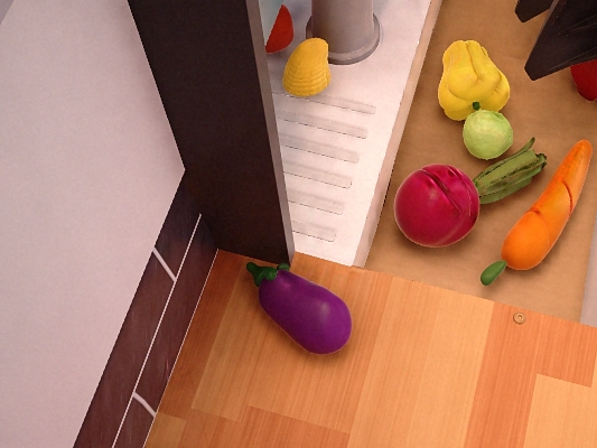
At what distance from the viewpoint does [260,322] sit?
0.498 metres

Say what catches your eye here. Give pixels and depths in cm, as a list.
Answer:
- purple eggplant (317,313): 46.7 cm
- dark pink beet (430,194): 55.6 cm
- light green vegetable (493,134): 60.8 cm
- yellow ridged toy (308,56): 54.3 cm
- orange carrot (559,203): 57.7 cm
- yellow bell pepper (474,91): 61.5 cm

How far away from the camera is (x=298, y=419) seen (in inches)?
18.57

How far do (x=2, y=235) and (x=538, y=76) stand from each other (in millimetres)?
399

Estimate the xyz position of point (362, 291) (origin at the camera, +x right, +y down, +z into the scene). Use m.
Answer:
(0.037, 0.039, 0.502)

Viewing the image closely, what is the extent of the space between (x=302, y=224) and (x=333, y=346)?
86 millimetres

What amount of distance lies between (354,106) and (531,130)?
0.160 metres

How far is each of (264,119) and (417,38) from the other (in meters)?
0.244

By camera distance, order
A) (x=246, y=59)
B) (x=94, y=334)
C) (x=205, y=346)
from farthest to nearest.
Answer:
(x=205, y=346) > (x=94, y=334) > (x=246, y=59)

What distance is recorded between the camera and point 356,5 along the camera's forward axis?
20.97 inches

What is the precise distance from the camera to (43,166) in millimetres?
288

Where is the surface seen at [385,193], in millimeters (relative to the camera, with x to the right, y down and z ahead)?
(64, -22, 631)

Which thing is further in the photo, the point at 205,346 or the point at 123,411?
the point at 205,346

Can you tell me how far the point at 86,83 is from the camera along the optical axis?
0.305 metres

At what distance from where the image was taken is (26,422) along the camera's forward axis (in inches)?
12.73

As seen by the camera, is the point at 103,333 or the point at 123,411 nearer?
the point at 103,333

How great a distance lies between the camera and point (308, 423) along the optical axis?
0.470 m

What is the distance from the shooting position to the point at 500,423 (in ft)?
1.525
